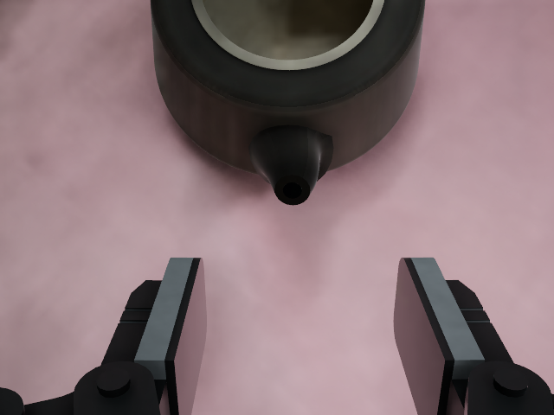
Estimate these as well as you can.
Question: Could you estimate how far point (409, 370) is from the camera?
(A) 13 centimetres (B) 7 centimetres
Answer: A

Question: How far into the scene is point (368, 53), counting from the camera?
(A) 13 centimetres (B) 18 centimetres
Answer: B

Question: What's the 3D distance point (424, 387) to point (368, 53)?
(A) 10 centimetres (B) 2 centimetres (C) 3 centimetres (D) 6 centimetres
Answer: A

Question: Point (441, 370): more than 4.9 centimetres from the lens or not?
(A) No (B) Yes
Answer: B

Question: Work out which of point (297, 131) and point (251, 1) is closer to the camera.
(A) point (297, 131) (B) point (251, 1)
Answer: A

